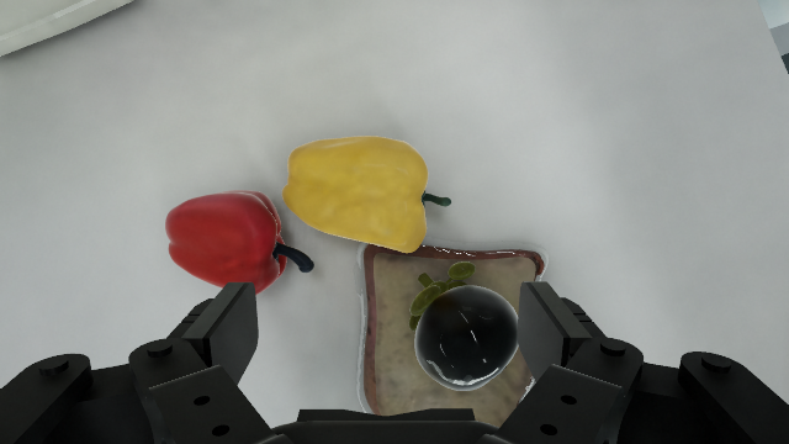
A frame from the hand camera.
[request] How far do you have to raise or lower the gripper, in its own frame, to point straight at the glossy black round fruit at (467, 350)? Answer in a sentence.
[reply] In gripper coordinates, the vertical delta from the gripper's pointing axis to the glossy black round fruit at (467, 350) is 71 millimetres down.
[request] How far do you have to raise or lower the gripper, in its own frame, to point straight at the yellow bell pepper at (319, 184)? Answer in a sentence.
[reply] In gripper coordinates, the vertical delta from the gripper's pointing axis to the yellow bell pepper at (319, 184) is 13 millimetres up.
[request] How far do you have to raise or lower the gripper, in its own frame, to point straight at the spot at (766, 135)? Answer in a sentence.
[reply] In gripper coordinates, the vertical delta from the gripper's pointing axis to the spot at (766, 135) is 37 millimetres up.
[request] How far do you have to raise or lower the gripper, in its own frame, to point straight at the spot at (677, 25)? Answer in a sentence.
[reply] In gripper coordinates, the vertical delta from the gripper's pointing axis to the spot at (677, 25) is 103 millimetres up.
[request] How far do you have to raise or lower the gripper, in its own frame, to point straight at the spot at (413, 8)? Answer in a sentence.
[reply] In gripper coordinates, the vertical delta from the gripper's pointing axis to the spot at (413, 8) is 115 millimetres up.
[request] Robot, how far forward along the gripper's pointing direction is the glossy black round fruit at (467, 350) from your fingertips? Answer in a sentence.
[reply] Along where the gripper points, the separation between its tips and the glossy black round fruit at (467, 350) is 96 millimetres.
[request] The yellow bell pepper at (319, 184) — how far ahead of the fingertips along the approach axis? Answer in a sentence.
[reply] In the pointing direction, the distance still to close between the jaws and the yellow bell pepper at (319, 184) is 134 millimetres.
